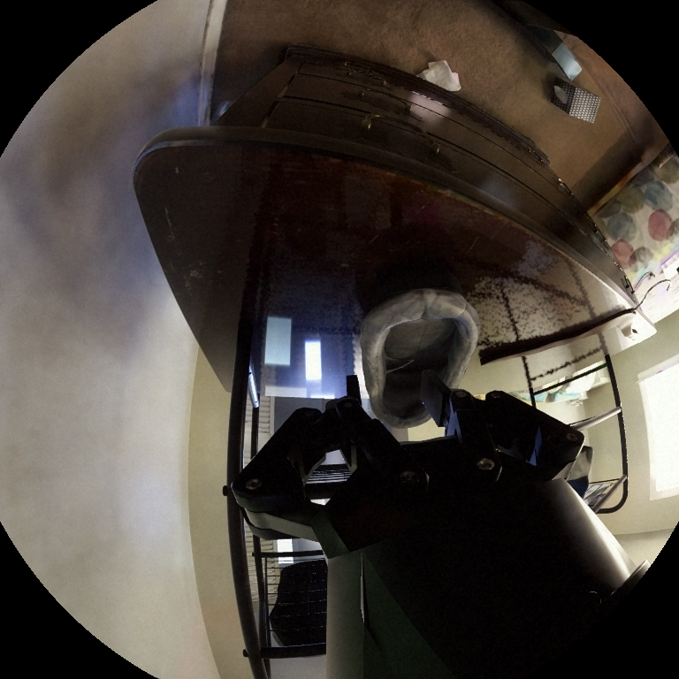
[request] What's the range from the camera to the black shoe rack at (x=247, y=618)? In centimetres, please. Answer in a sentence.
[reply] The depth of the black shoe rack at (x=247, y=618) is 11.9 cm.
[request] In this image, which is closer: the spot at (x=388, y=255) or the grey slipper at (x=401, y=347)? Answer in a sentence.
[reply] Looking at the spot at (x=388, y=255) and the grey slipper at (x=401, y=347), the camera sits closer to the spot at (x=388, y=255).
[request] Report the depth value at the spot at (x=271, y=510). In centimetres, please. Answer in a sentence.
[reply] From the lens, the spot at (x=271, y=510) is about 7.0 cm away.
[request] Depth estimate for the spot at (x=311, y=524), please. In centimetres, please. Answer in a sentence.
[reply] Relative to the camera, the spot at (x=311, y=524) sits at a depth of 6.5 cm.
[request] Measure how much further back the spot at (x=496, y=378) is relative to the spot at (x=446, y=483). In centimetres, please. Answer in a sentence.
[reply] The distance from the camera to the spot at (x=496, y=378) exceeds that to the spot at (x=446, y=483) by 42.6 cm.
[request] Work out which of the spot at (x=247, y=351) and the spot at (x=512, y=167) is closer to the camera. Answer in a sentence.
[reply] For the spot at (x=247, y=351) versus the spot at (x=512, y=167), closer to the camera is the spot at (x=247, y=351).
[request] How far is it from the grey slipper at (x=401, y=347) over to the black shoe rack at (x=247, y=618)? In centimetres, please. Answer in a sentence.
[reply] Measured in 3D, the distance from the grey slipper at (x=401, y=347) to the black shoe rack at (x=247, y=618) is 27.3 cm.
